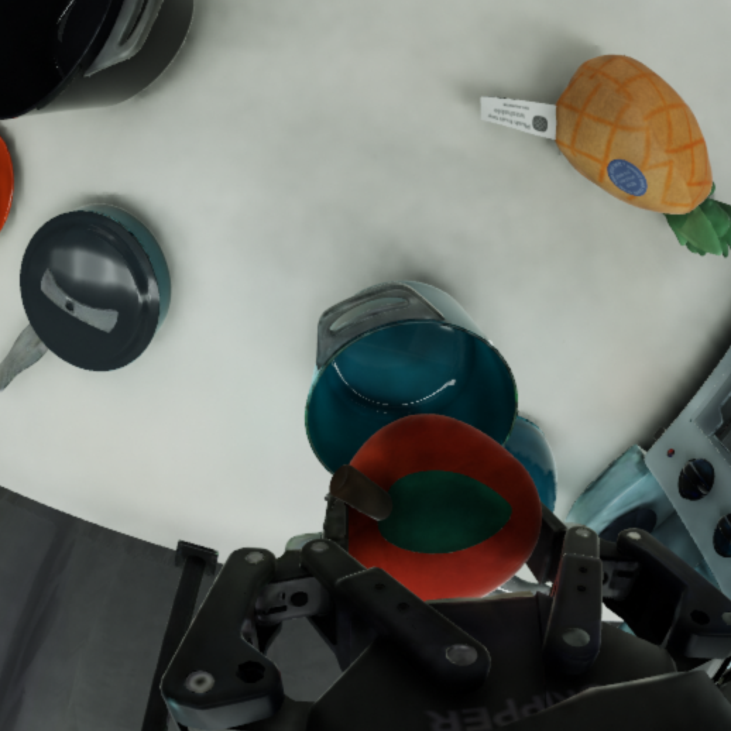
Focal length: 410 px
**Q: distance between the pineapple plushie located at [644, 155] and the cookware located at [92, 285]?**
310 mm

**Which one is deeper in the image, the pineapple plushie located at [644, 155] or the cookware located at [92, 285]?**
the cookware

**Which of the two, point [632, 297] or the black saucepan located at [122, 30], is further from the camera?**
point [632, 297]

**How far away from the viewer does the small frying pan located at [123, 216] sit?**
212 mm

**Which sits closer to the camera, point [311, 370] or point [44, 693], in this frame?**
point [311, 370]

